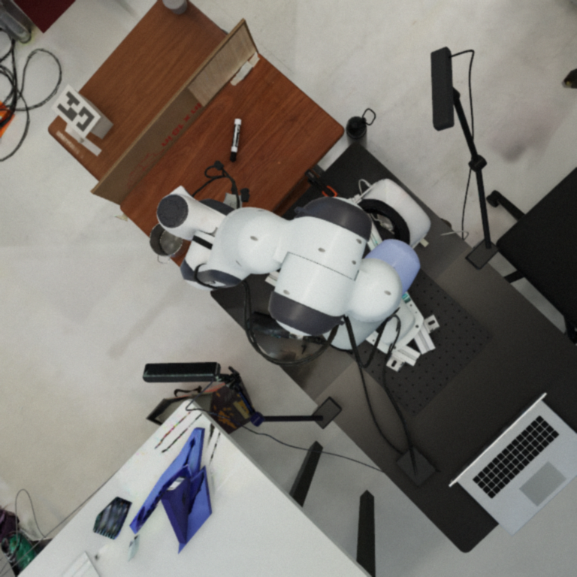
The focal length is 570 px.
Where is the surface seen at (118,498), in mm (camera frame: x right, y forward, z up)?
(-469, 1584, -579)

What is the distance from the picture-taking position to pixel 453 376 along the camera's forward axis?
153.8 cm

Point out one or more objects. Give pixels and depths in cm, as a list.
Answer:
- tag block (73, 110): 171.3 cm
- brown cardboard panel (125, 174): 158.6 cm
- laptop (532, 439): 150.2 cm
- dark hexagonal slab (107, 527): 158.3 cm

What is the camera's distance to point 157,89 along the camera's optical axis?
5.911ft

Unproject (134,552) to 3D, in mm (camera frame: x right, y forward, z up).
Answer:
(-420, 1570, -722)

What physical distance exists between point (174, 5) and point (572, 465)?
1.72m

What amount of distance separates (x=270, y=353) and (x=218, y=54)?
81.3cm

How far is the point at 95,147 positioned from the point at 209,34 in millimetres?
503

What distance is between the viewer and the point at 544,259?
1.81 metres

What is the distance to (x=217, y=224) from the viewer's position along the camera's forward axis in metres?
1.17

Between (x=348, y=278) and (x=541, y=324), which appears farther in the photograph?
(x=541, y=324)

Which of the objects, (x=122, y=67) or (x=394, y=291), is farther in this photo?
(x=122, y=67)

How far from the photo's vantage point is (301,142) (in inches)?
63.24

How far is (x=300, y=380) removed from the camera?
1.60 meters

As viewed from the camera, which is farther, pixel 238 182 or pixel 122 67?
pixel 122 67

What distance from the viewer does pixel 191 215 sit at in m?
1.15

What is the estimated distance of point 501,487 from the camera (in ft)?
4.95

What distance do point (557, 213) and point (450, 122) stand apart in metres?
0.83
